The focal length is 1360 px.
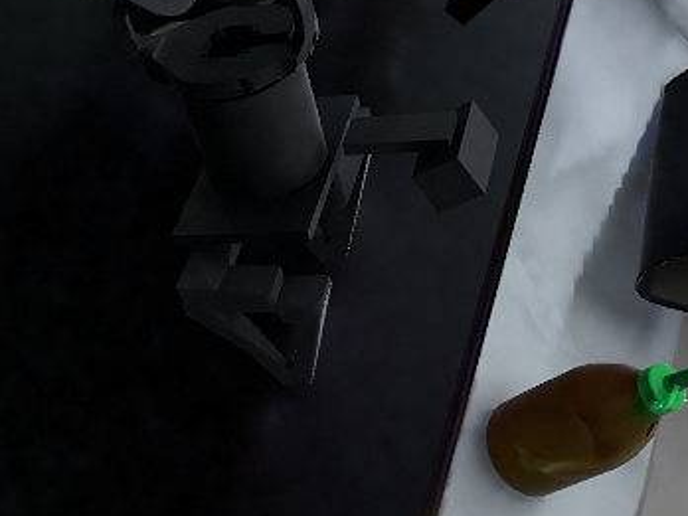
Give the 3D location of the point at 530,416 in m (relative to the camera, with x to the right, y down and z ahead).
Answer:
(0.106, 0.090, 0.771)

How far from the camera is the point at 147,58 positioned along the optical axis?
1.938 ft

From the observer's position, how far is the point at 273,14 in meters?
0.61

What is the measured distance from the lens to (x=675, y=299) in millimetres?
882

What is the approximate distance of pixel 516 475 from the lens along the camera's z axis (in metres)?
0.79

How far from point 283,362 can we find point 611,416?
0.637 ft

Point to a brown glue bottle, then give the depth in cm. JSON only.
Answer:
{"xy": [532, 428], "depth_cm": 76.8}

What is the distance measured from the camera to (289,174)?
0.61 meters

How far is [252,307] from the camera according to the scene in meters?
0.60

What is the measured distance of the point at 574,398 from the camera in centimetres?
74.9

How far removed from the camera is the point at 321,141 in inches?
24.55

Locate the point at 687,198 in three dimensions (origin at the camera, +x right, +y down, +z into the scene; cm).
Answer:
(22.1, -3.7, 89.8)
